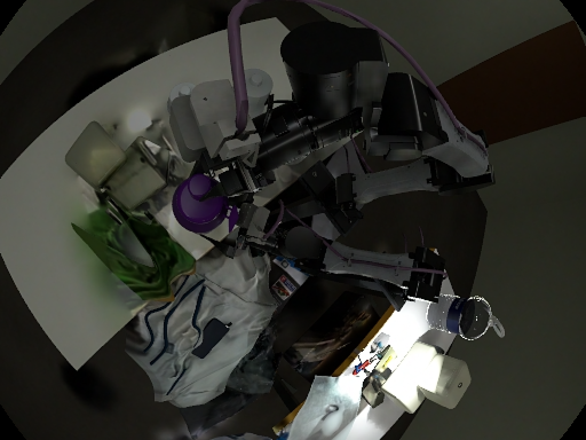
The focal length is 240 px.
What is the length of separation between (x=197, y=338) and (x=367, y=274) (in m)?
0.51

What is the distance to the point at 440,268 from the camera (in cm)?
40.3

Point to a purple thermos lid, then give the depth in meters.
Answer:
[190,204], 0.297 meters

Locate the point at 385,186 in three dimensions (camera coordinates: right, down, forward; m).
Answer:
(0.193, -0.071, 0.470)

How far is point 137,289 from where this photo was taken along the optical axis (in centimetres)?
49.5

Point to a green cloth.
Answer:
(161, 249)

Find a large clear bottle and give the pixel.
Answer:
(460, 320)

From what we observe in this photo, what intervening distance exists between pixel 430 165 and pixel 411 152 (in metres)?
0.25

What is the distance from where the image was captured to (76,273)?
1.407ft

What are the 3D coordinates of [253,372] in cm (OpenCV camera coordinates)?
(-16.4, 63.5, 84.1)

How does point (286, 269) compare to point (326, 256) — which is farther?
point (286, 269)

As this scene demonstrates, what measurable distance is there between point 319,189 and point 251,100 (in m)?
0.31

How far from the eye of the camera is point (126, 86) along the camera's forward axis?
0.51 m

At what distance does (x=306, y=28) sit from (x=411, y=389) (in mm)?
1046

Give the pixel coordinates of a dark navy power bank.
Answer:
(220, 330)

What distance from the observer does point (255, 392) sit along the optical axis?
80.3 centimetres

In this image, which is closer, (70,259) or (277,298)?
(70,259)

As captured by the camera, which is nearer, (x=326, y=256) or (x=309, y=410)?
(x=326, y=256)

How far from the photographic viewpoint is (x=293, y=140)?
20.6 centimetres

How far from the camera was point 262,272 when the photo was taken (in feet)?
2.39

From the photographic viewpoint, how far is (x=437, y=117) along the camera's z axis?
0.647 ft

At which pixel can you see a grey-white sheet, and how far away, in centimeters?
[335, 397], 61.8 centimeters
